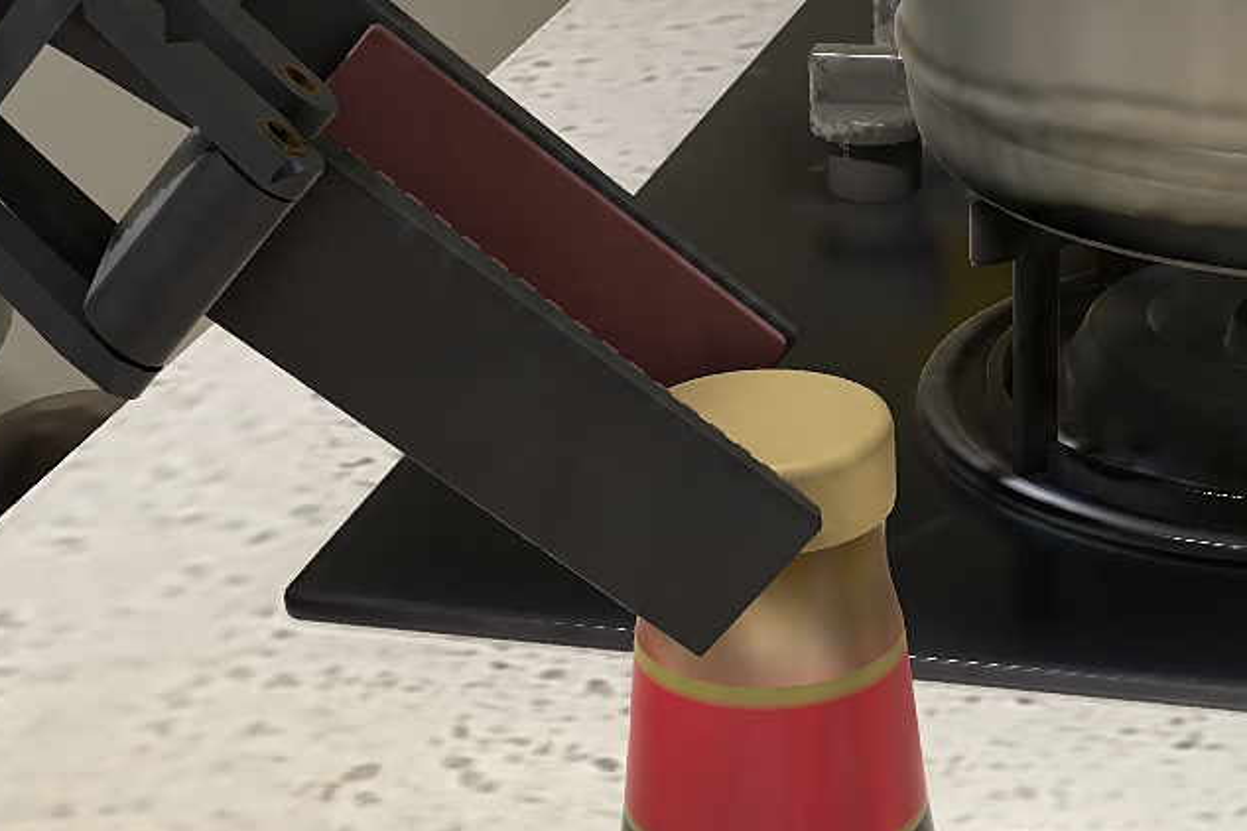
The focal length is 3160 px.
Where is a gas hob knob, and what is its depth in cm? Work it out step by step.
Pixel: (859, 85)
Edge pixels: (865, 45), (865, 200)
Apparent span = 200 - 45 = 155 px
Real span ≈ 4.9 cm
Distance from the camera = focal length * real span / apparent span = 3160 * 4.9 / 155 = 99.9 cm
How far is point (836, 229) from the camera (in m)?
0.99
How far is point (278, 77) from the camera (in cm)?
34.0
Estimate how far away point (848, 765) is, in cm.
40.2
